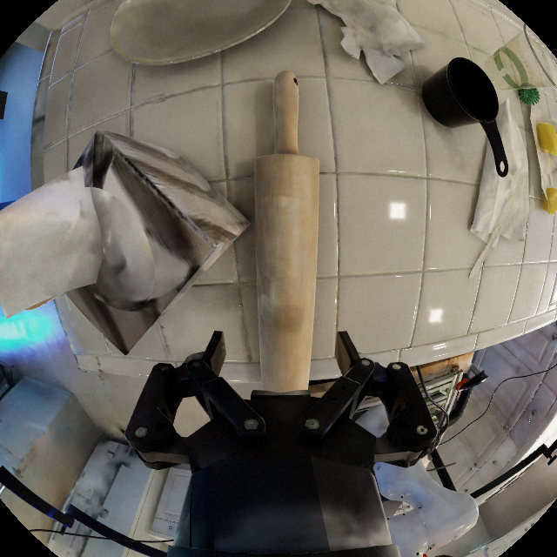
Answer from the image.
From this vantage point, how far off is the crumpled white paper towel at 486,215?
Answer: 0.226 metres
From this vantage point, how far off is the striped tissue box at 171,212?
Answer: 0.116 metres
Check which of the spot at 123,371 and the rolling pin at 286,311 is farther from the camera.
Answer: the spot at 123,371
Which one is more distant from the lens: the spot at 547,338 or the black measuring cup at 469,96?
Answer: the spot at 547,338
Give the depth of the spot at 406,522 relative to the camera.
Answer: 0.234 metres
